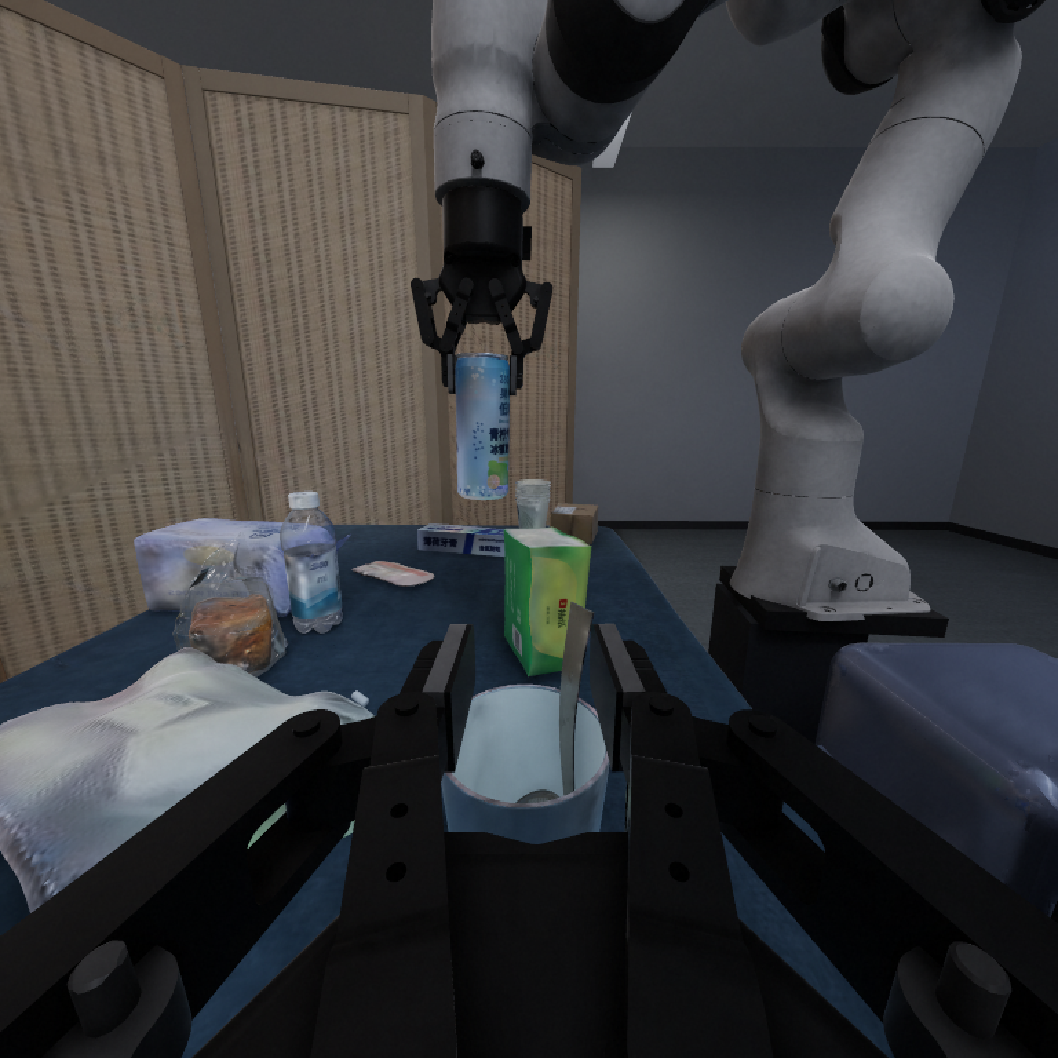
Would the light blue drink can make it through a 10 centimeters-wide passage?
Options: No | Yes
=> Yes
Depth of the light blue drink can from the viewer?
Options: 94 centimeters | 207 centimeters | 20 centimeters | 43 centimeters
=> 43 centimeters
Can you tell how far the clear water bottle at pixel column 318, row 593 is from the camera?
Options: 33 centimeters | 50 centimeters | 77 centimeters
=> 50 centimeters
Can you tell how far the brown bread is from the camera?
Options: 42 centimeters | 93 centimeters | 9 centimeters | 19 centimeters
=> 42 centimeters
